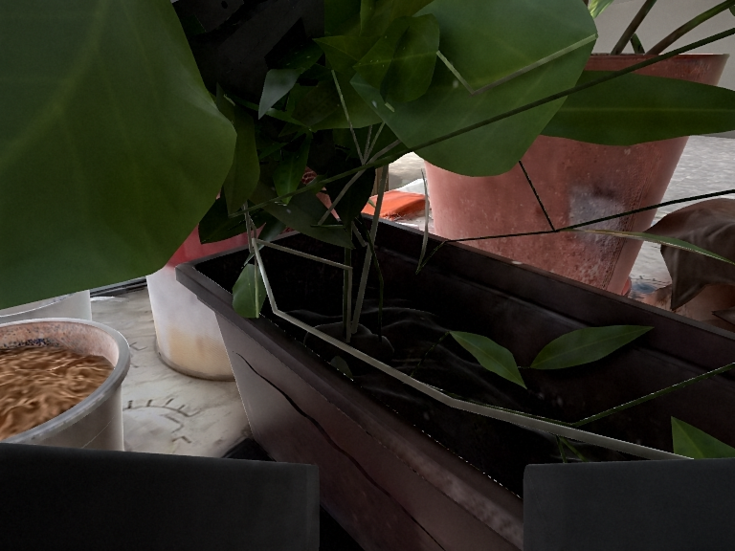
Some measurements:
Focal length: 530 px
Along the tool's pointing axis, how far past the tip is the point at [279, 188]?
15.5 centimetres

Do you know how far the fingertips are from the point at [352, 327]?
24.1 centimetres

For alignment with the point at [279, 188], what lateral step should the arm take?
4.6 centimetres left

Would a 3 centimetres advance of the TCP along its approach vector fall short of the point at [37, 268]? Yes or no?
No

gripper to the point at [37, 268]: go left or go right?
Left

